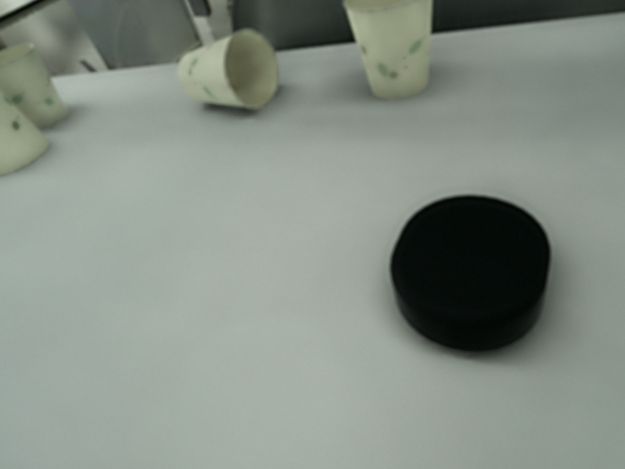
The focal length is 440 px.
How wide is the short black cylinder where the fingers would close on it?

2.7 in

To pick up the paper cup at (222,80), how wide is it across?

2.6 in

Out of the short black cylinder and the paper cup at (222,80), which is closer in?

the short black cylinder

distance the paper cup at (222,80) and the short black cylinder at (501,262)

11.8 in

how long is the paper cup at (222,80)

3.9 in

